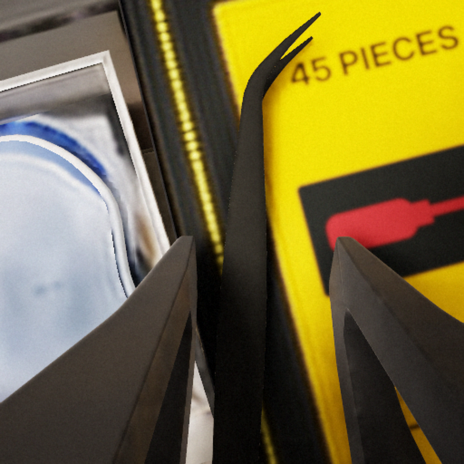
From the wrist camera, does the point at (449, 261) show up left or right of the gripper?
right
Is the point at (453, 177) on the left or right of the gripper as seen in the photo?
right
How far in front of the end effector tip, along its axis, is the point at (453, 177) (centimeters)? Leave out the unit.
1.8
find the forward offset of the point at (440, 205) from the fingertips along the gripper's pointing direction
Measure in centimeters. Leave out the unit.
1.4
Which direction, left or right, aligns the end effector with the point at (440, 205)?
right
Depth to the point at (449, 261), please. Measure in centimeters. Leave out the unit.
11.4
